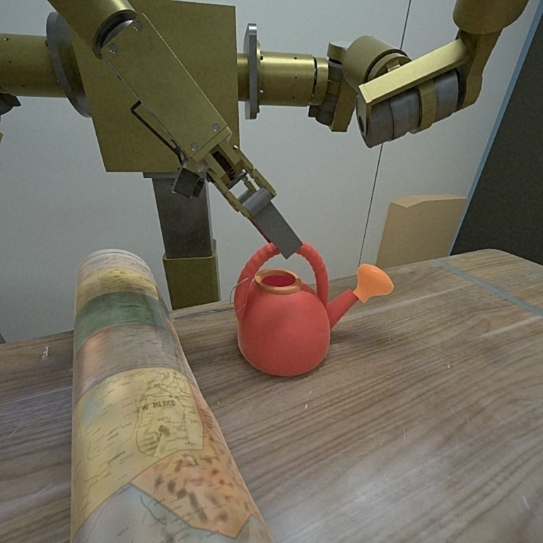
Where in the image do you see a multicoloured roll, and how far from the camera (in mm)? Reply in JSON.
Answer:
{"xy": [136, 463], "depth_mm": 149}

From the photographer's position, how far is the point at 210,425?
0.635 feet

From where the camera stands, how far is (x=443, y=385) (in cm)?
31.3

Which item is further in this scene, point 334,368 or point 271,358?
point 334,368

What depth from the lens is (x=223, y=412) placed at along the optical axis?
0.911 feet

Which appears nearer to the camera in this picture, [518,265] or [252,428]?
[252,428]

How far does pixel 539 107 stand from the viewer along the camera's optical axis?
1391mm

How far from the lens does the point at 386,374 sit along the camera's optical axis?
326 mm

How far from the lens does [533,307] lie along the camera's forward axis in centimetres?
45.7

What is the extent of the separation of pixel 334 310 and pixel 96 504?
0.935 feet

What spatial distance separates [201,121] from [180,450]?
9.08 inches

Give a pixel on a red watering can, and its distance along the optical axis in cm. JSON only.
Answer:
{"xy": [277, 328], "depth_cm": 29.8}

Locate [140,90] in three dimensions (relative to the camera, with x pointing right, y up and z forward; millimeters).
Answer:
(-96, 133, 195)

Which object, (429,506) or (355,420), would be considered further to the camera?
(355,420)

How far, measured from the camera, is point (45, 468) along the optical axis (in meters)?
0.230

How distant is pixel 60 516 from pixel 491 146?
2.261 m

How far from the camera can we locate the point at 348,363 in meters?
0.339

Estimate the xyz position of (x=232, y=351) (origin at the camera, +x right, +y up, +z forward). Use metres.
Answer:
(-0.051, -0.106, 0.352)

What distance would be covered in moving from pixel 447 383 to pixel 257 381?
22.6 cm
